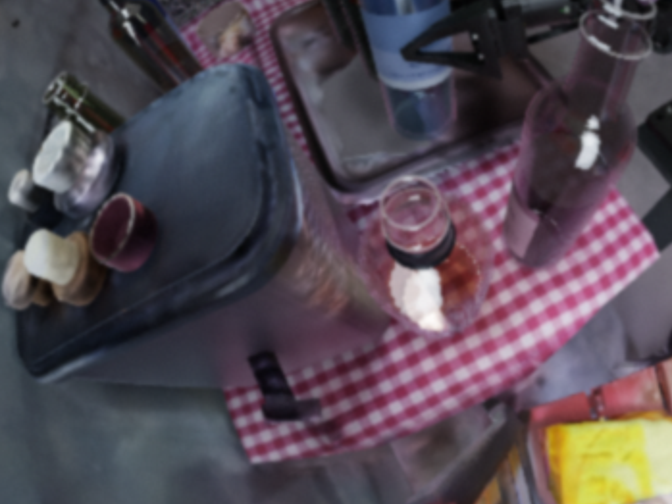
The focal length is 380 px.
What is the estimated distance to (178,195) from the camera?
158 mm

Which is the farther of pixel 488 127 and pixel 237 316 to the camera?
pixel 488 127

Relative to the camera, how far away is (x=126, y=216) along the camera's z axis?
0.527 feet

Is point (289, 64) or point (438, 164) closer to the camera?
point (438, 164)

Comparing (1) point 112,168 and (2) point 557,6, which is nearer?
(1) point 112,168

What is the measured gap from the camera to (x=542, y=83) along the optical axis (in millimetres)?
377

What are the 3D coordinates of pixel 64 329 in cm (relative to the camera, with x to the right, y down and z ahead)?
(-14.0, 3.7, 16.0)

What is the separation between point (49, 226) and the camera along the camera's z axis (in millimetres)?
184

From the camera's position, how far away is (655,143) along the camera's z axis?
12.47 inches

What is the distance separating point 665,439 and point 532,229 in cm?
48.9

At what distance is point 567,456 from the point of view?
0.433 m

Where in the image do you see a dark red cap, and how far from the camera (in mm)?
(122, 249), 138 mm

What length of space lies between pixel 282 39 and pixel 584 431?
764 mm

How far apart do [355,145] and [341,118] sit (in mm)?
47

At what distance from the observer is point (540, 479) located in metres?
0.469

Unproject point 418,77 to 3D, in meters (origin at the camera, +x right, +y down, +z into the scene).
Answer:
(0.068, -0.154, 0.310)

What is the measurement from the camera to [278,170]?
0.488ft

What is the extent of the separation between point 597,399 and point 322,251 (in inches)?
22.11
